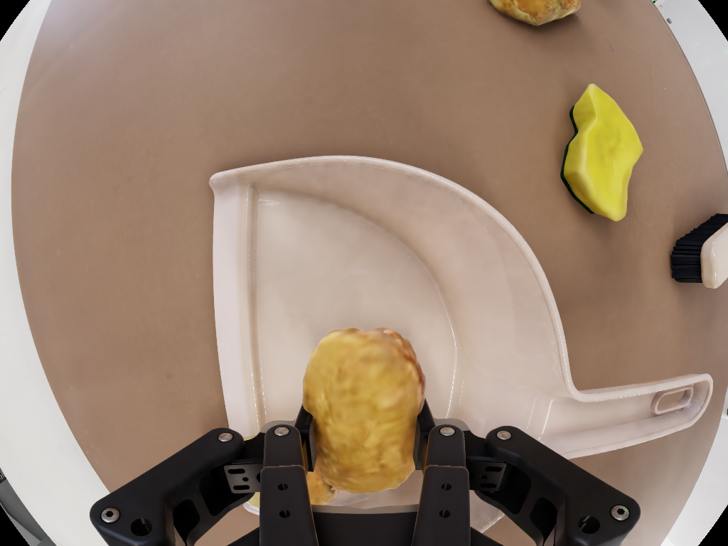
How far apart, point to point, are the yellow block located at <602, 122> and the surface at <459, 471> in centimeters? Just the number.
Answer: 19.3
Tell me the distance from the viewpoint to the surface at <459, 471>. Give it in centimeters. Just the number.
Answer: 6.1
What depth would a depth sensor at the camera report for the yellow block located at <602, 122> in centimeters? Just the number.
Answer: 12.1
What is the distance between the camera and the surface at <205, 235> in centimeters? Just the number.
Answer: 15.1
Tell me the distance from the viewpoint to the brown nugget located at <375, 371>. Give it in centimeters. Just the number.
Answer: 9.8
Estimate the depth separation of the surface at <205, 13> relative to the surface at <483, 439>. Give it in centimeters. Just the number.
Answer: 5.1
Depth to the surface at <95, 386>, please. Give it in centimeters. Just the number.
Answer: 16.1
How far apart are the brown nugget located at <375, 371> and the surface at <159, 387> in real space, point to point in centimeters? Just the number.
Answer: 16.3
